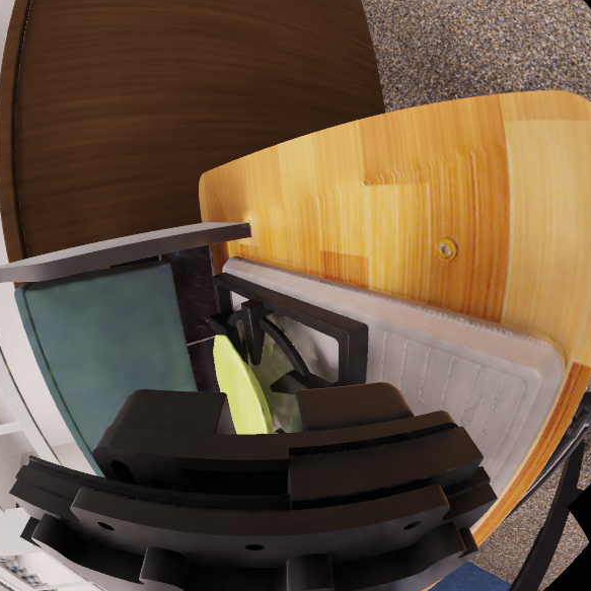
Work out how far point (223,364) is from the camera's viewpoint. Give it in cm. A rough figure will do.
20

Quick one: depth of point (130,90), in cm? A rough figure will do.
27

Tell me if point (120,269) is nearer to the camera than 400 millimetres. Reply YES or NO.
YES

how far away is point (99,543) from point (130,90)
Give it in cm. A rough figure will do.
44

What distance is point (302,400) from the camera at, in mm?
48

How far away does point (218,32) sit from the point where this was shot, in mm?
315

